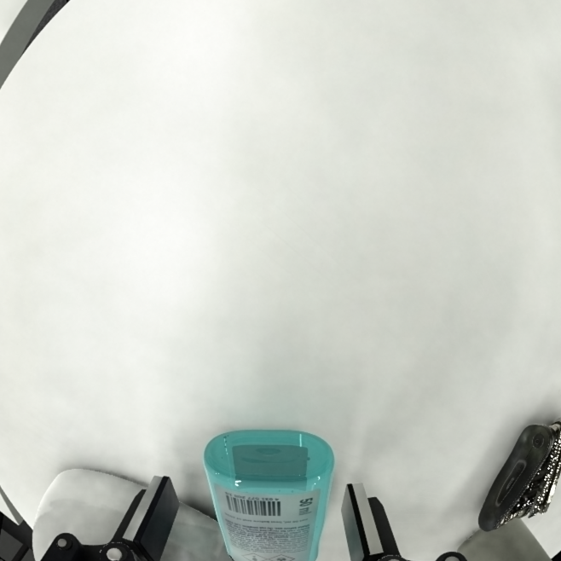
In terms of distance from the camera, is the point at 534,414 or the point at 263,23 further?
the point at 534,414

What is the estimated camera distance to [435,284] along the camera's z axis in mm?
98

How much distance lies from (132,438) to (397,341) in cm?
12.7

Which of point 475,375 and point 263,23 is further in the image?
point 475,375

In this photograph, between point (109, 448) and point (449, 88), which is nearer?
point (449, 88)

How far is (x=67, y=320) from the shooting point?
0.10 metres

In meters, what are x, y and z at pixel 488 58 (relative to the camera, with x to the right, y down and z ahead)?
(0.100, -0.107, 0.080)

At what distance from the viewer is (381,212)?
0.09 metres

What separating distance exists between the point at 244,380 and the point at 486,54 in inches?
7.36

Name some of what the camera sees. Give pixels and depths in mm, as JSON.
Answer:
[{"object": "turquoise bottle", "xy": [260, 465], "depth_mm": 84}]

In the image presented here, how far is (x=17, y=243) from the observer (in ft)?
0.31

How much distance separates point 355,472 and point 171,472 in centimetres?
9.0

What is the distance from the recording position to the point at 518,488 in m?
0.09

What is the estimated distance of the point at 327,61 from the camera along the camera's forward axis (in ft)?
0.28

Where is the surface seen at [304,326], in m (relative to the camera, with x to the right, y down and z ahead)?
(0.009, 0.016, 0.100)

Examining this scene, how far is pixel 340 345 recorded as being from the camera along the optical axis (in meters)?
0.10

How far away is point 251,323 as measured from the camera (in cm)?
10.0

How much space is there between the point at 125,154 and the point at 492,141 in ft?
0.49
